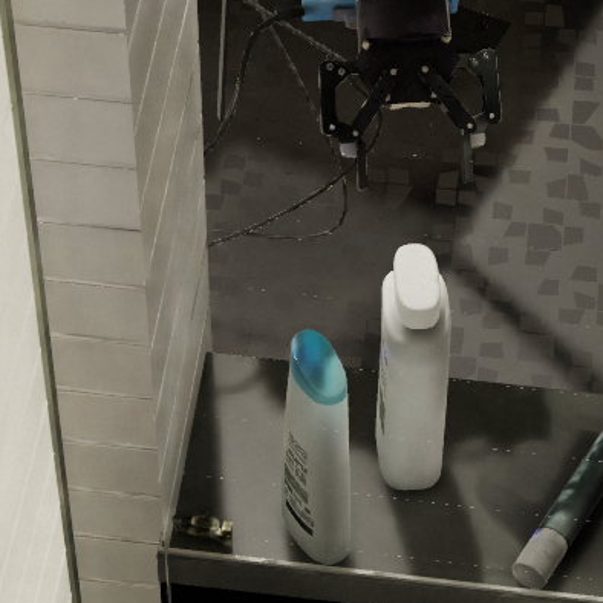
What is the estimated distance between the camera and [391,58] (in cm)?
197.9

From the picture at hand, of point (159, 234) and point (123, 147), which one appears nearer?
point (159, 234)

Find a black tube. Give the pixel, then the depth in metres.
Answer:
(583, 492), 2.003 metres

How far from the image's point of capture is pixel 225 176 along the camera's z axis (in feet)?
11.614

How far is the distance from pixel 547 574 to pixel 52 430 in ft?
1.747

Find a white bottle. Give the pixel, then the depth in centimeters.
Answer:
(418, 285), 189.2 centimeters

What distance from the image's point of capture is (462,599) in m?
1.981

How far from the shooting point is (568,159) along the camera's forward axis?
11.695ft

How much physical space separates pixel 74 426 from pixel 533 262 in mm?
1269

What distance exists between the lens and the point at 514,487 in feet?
6.698

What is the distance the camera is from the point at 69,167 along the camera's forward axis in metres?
2.034

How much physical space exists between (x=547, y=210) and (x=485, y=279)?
16.0cm

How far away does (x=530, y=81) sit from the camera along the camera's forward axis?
3671 mm

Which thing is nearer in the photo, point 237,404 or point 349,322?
point 237,404

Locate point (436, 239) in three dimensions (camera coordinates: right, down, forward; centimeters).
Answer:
(18.8, -8.6, 346.2)

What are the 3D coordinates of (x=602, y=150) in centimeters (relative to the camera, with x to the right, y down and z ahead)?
(43.3, -21.7, 357.7)

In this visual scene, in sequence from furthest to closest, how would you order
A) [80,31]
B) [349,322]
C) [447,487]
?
[349,322], [447,487], [80,31]

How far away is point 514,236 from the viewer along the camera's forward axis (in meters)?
3.466

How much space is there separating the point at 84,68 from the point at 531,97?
1.780 metres
